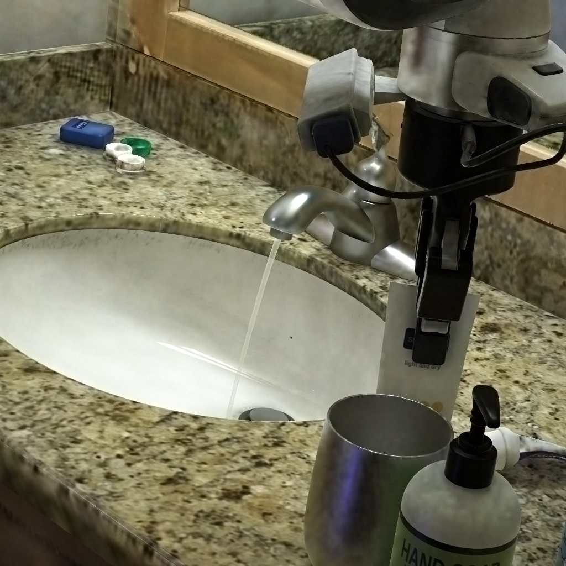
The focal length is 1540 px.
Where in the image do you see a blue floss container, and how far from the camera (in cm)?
(76, 127), 165.8 cm

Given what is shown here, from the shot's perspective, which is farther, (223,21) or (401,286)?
(223,21)

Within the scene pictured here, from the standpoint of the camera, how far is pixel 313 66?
100.3 cm

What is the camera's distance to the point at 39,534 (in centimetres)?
112.8

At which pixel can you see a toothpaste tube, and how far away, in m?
(517, 448), 1.105 m

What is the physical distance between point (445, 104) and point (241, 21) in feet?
2.445

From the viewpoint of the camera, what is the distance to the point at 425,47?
2.990ft

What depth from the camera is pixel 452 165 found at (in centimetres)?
93.3

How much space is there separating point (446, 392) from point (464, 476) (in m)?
0.189

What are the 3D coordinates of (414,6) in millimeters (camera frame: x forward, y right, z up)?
(834, 71, 150)

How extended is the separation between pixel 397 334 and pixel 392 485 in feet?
0.446

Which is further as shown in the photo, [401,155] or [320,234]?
[320,234]

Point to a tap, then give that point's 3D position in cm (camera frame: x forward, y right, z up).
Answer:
[352,230], at (143.1, 6.5, 4.9)

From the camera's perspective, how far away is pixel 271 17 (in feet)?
5.231

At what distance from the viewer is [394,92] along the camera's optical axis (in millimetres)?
938

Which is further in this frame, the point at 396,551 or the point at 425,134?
the point at 425,134

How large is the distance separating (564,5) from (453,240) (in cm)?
48.0

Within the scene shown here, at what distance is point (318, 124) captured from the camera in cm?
87.9

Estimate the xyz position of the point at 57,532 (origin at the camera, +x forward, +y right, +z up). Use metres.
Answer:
(1.111, -0.163, -0.180)

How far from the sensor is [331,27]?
1539 mm
